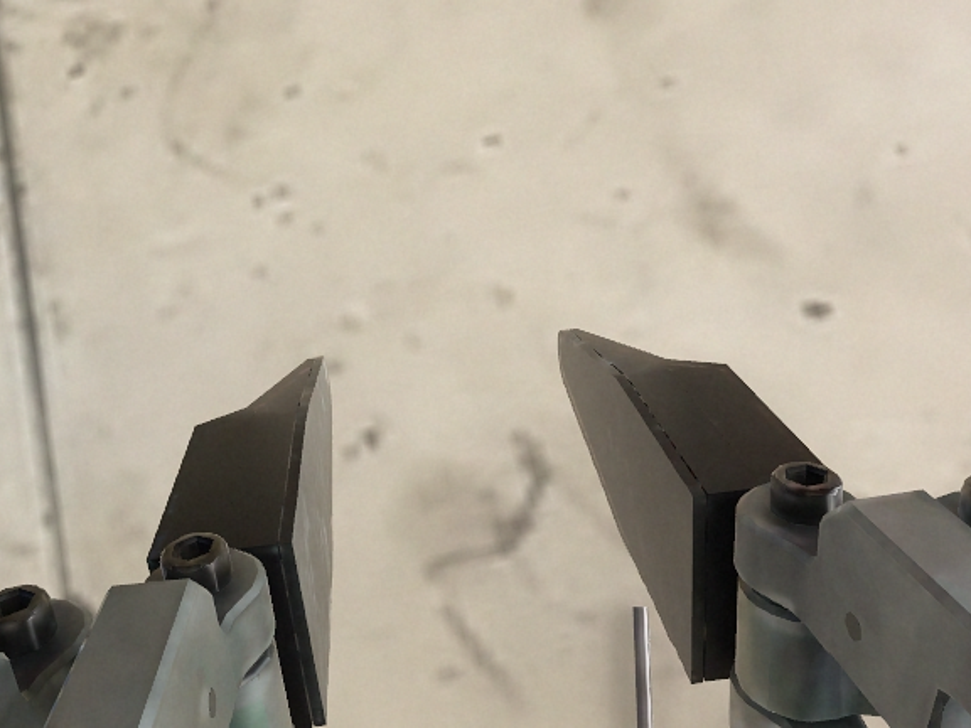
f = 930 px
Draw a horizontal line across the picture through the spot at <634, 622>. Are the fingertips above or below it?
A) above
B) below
A
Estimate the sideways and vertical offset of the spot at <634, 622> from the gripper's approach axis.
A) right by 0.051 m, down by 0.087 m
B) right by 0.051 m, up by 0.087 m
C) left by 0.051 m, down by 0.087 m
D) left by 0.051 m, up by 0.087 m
A
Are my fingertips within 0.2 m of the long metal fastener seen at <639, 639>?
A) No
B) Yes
B
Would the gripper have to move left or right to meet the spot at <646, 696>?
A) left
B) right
B
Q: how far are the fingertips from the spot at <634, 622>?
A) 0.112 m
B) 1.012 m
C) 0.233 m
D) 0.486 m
A
